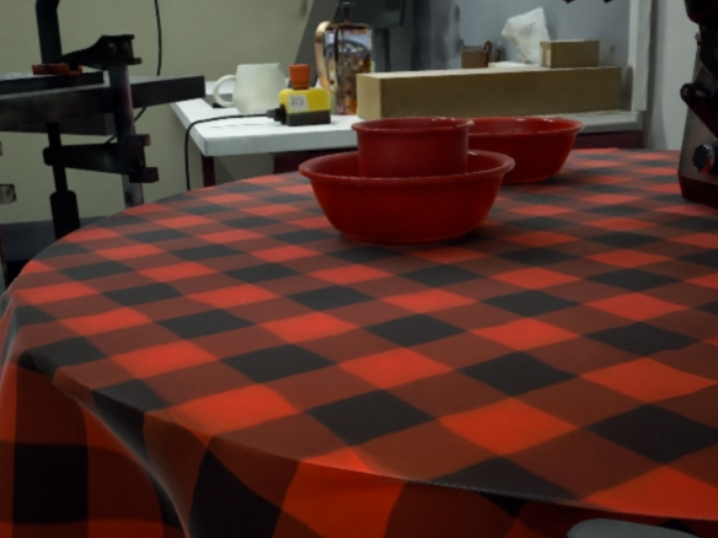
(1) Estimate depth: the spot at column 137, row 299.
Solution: Somewhere near 22.6 in.
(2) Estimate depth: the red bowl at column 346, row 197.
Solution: Somewhere near 26.1 in.
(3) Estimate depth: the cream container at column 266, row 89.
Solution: Somewhere near 72.8 in.
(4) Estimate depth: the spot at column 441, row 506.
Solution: Somewhere near 13.3 in.
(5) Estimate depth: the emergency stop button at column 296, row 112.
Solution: Somewhere near 63.0 in.
